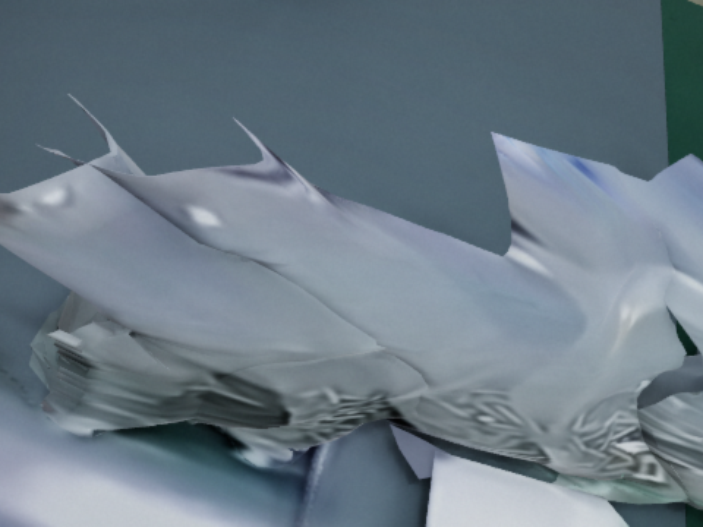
depth reading for the surface at <59, 501> ... 0.437 meters.
camera proximity the surface at <579, 293> vs the surface at <494, 120> ... The surface at <579, 293>.
the surface at <273, 12> or the surface at <141, 155> in front ... The surface at <141, 155>.
